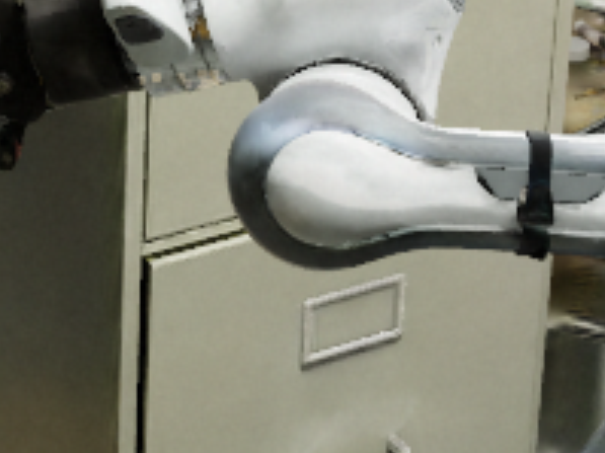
The z-distance from the camera to the surface at (104, 199) is 9.0 feet.
The z-distance from the camera to the surface at (77, 114) is 9.0 feet.
The z-distance from the camera to the surface at (290, 98) is 6.8 feet.
The z-distance from the camera to the surface at (396, 65) is 7.1 feet.
The z-distance from the camera to the surface at (98, 399) is 9.2 feet.
The z-distance from the camera to the surface at (560, 162) is 6.8 feet.
Along the camera's viewing axis, the surface at (180, 193) is 9.0 feet out.
From the surface at (98, 399) to the surface at (104, 199) it is 0.5 feet.
